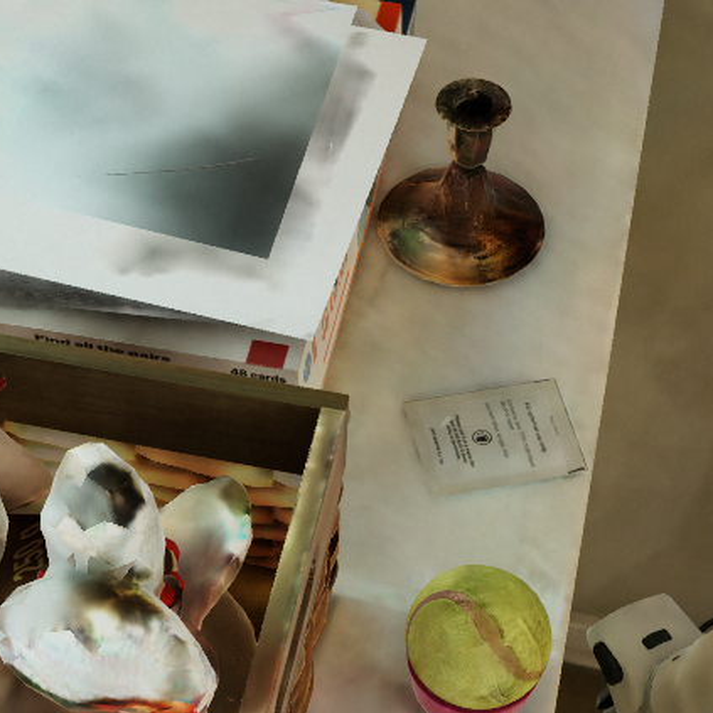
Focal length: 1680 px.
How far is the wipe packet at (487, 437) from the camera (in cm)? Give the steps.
Real size ≈ 8.1 cm
Endpoints: (418, 450), (571, 423)
Apparent size = √((571 - 418)² + (450 - 423)²) = 155 px
Distance from the camera = focal length · real size / apparent size = 1680 · 8.1 / 155 = 87.8 cm
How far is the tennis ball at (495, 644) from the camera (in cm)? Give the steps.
Real size ≈ 6.2 cm
Endpoints: (412, 604), (544, 669)
Apparent size = √((544 - 412)² + (669 - 604)²) = 147 px
Distance from the camera = focal length · real size / apparent size = 1680 · 6.2 / 147 = 70.9 cm
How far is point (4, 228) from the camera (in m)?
0.792
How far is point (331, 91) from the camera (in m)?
0.842
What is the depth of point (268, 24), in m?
0.874
